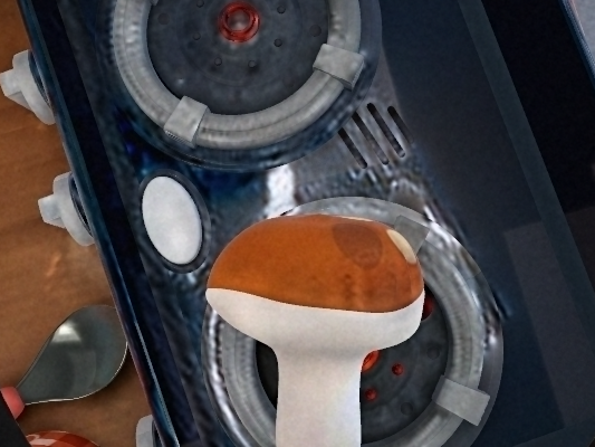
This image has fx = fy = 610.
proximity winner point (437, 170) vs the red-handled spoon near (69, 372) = point (437, 170)
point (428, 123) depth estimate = 198 millimetres
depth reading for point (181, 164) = 198 millimetres
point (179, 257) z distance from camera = 192 millimetres
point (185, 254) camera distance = 192 millimetres
